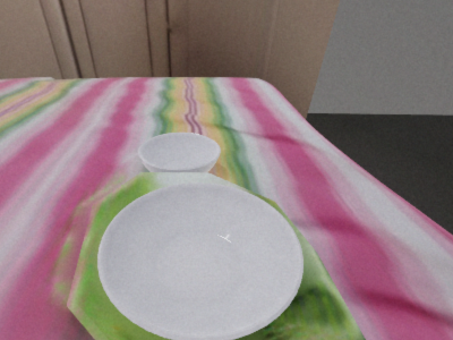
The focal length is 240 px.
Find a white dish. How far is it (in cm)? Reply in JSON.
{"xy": [178, 144], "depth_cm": 19.1}
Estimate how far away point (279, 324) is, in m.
0.088
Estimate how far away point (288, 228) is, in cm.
10.2
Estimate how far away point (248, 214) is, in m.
0.120
